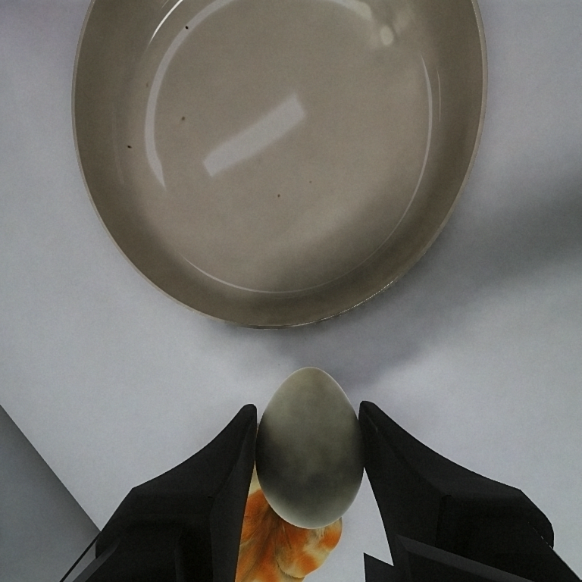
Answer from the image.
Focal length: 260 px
Camera distance of the egg at pixel [310, 492] (mm)?
Answer: 93 mm
How far is the spot at pixel [377, 14] from me, looking through this camera (mm)?
Answer: 138 mm
So how far away from us is the spot at pixel [248, 380] in this picture (mm)?
Answer: 196 mm
How far from the camera would you say the spot at pixel [420, 427] is (mm)?
Answer: 182 mm
Is the spot at pixel [256, 233] nearer than 230 mm to the camera or not? Return a boolean.
Answer: true
Could you estimate how far the spot at pixel [151, 123] is from the camera (mm)?
Answer: 167 mm
